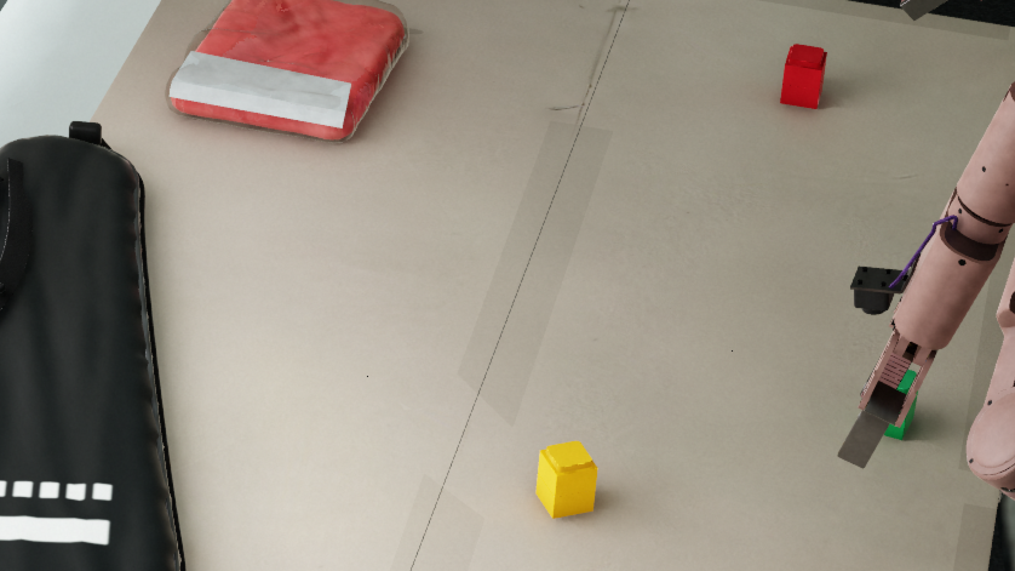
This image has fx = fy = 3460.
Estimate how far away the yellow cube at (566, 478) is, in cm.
244.5
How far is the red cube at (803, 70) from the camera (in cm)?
289.3
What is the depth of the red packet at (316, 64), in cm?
289.2
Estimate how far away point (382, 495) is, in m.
2.470
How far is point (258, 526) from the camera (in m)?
2.432
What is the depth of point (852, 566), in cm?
243.5
